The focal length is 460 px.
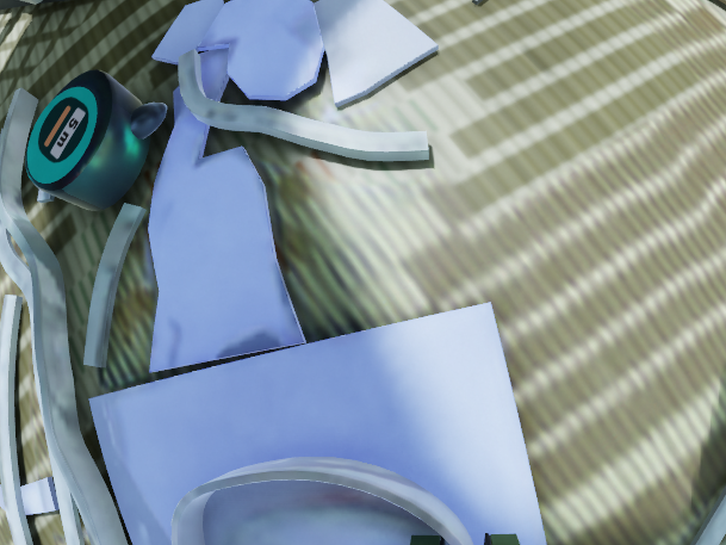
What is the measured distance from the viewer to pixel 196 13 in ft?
0.69

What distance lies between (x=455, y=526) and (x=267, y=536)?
0.05 metres

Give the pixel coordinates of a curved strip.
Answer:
(395, 141)

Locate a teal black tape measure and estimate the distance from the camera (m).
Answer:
[103, 162], 0.169 m

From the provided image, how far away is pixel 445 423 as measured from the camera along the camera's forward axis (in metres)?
0.14

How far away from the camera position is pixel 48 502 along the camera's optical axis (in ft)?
0.55

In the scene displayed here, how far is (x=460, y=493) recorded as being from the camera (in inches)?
5.33

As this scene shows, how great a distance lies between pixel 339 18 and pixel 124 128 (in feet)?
0.34

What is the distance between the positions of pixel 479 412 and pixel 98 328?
159mm

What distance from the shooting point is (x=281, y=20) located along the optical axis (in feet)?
0.63

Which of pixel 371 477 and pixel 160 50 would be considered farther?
pixel 160 50

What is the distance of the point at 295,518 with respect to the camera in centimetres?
11.3

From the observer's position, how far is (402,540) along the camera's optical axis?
10.6 cm

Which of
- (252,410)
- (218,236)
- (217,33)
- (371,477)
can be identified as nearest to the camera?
(371,477)

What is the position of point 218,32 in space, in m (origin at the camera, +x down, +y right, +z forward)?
(-0.115, -0.073, 0.198)

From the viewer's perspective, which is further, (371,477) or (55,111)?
(55,111)

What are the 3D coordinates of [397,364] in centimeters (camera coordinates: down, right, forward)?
(3.0, 1.1, 14.8)

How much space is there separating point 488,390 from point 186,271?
0.12 m

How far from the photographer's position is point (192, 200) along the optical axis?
18.2cm
